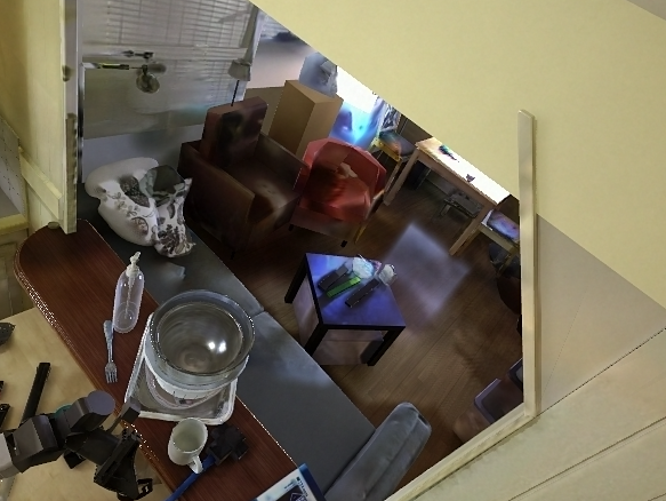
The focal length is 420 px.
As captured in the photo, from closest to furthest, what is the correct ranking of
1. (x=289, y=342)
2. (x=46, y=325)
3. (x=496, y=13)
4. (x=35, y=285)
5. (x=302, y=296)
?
(x=496, y=13), (x=35, y=285), (x=46, y=325), (x=289, y=342), (x=302, y=296)

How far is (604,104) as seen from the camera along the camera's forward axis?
1.352ft

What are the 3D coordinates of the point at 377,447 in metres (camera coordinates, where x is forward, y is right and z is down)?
(1.741, 0.182, 0.801)

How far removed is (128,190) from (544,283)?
2.201m

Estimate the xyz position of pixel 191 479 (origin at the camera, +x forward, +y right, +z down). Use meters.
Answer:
(1.029, -0.340, 0.549)

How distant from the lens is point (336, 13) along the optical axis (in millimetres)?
553

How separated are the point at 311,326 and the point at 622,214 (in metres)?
2.338

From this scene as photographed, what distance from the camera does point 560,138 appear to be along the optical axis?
0.445 m

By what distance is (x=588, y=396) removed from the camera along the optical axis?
20.46 inches

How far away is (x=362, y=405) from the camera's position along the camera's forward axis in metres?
2.649

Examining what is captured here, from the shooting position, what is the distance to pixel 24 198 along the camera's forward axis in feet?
4.951

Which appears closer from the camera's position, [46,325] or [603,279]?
[603,279]

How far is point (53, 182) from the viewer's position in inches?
52.18

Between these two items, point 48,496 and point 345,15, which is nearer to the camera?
point 345,15

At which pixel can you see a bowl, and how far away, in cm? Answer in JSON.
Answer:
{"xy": [193, 332], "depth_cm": 118.4}

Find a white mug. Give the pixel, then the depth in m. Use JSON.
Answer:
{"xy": [191, 434], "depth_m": 1.091}

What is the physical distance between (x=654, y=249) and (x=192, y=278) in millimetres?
2124

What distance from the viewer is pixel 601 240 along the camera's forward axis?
0.454 meters

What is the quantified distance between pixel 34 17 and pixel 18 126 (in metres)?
0.432
